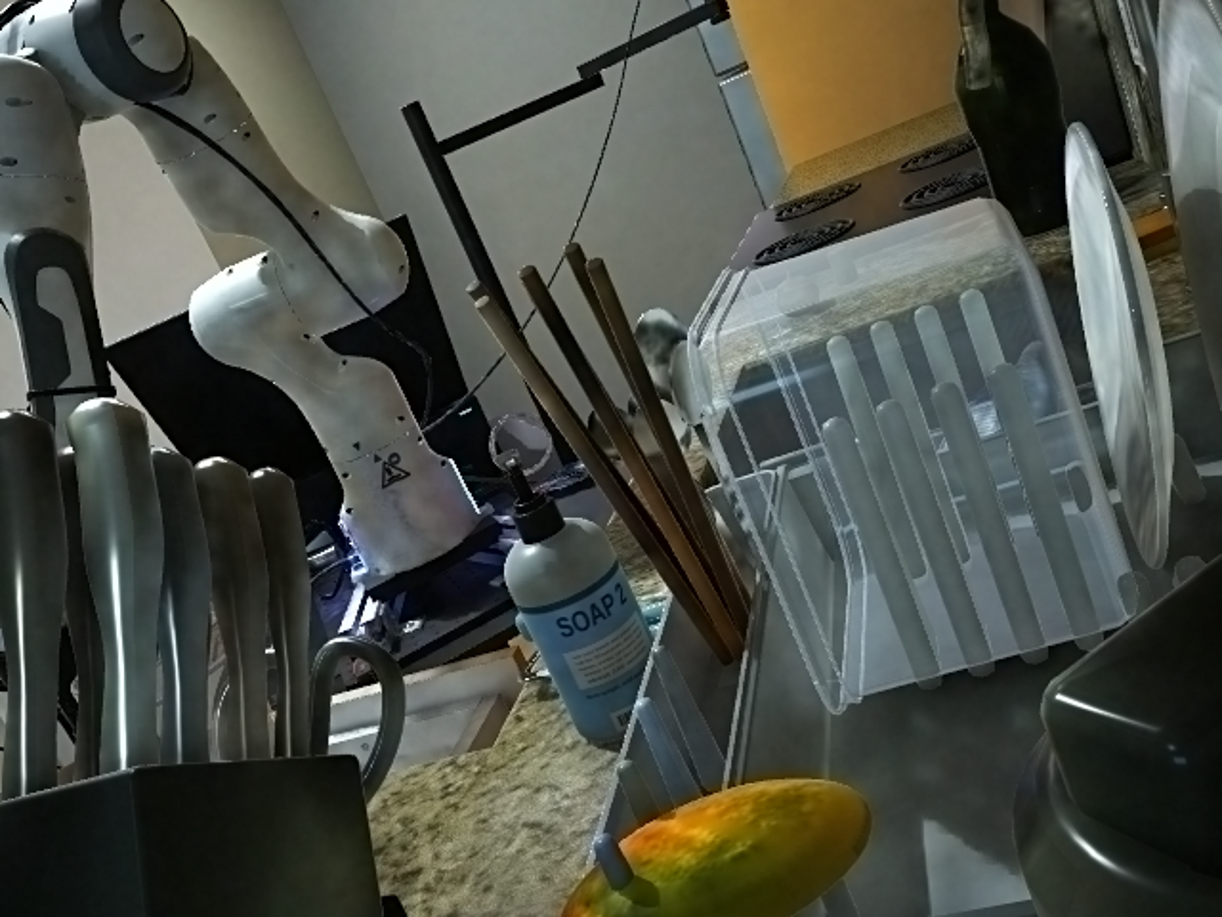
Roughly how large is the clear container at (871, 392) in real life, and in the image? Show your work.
Physical size ≈ 21.8 cm
Opposite edges: (839, 242), (972, 666)
Size in pixels = √((972 − 839)² + (666 − 242)²) = 444 px
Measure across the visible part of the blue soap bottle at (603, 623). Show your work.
Physical size ≈ 6.5 cm
Opposite edges: (540, 653), (639, 607)
Size in pixels = √((639 − 540)² + (653 − 607)²) = 109 px
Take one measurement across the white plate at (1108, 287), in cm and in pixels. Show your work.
Physical size ≈ 19.2 cm
Opposite edges: (1083, 124), (1164, 557)
Size in pixels = √((1164 − 1083)² + (557 − 124)²) = 441 px
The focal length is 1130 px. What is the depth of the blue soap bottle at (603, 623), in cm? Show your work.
Depth = focal length × physical size ÷ size in pixels = 1130 × 6.5 ÷ 109 = 67.4 cm
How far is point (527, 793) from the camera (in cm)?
66.3
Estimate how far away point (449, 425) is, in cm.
180.9
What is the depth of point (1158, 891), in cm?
16.7
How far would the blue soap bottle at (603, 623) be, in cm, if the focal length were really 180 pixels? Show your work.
Depth = focal length × physical size ÷ size in pixels = 180 × 6.5 ÷ 109 = 10.7 cm
